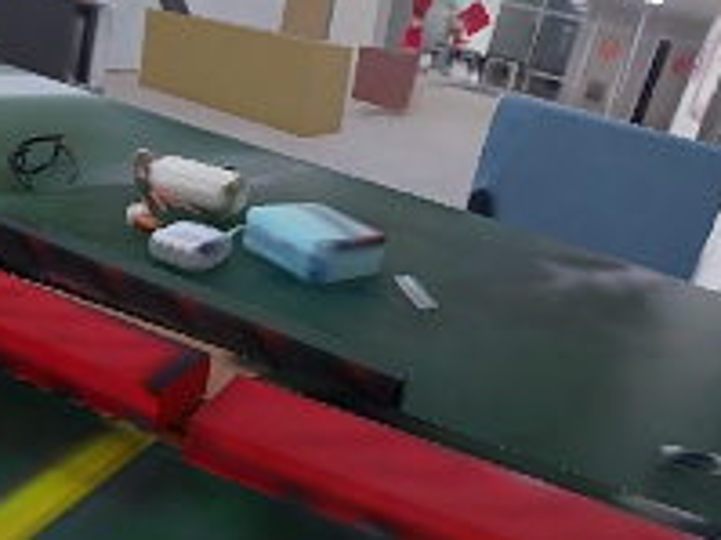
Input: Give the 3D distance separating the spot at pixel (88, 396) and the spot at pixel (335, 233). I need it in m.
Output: 0.295
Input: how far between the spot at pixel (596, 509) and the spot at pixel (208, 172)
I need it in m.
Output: 0.486
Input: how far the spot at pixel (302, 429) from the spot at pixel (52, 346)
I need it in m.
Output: 0.114
